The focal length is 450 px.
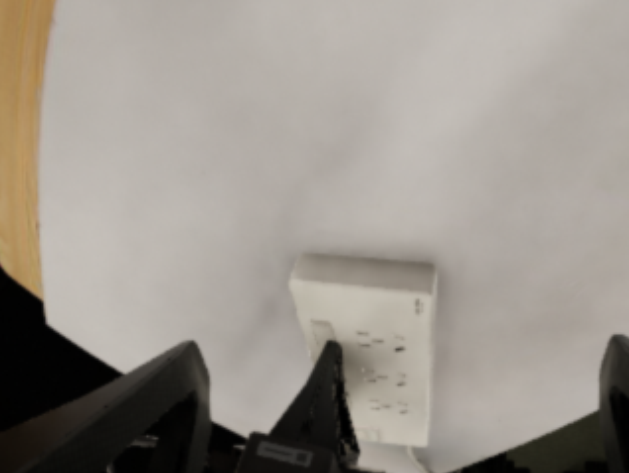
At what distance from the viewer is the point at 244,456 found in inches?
7.45

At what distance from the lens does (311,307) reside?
28.2cm

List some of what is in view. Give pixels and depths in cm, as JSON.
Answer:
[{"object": "white power strip", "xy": [394, 396], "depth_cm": 32.9}]

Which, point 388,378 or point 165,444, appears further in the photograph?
point 388,378

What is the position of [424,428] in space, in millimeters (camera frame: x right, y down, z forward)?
(87, 164, 354)

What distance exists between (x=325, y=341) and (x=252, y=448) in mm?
120

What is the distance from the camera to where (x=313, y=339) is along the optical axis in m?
0.305

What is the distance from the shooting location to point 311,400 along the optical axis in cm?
26.4

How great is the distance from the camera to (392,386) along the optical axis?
1.049 ft

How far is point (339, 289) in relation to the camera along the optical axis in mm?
264

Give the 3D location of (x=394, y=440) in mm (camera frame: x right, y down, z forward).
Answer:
(66, 187, 383)

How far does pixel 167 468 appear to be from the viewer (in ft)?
0.296

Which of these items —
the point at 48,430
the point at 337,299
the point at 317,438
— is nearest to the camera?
the point at 48,430

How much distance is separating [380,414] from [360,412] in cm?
1.7

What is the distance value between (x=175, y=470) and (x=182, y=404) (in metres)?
0.016

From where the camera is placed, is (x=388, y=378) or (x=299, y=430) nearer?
(x=299, y=430)

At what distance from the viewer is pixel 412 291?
0.818ft

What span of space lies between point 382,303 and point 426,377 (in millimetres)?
80
